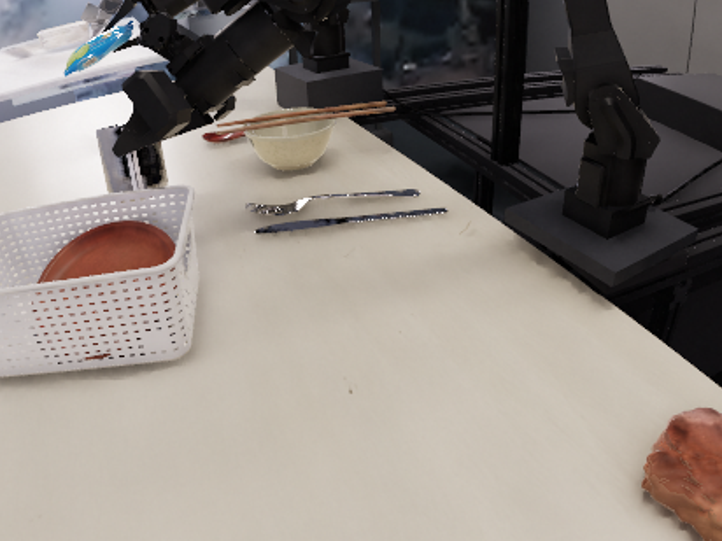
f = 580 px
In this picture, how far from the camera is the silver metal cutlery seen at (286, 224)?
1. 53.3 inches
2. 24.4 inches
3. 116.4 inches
2
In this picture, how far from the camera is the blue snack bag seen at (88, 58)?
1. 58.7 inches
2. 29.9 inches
2
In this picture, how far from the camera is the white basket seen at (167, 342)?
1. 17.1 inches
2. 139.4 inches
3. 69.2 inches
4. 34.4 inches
1
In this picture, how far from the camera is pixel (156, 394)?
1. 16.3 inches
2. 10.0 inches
1
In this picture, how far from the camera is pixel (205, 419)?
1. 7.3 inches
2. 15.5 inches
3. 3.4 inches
2
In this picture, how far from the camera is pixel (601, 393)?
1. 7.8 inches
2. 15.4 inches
2
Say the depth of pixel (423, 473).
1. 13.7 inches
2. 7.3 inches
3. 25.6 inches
1
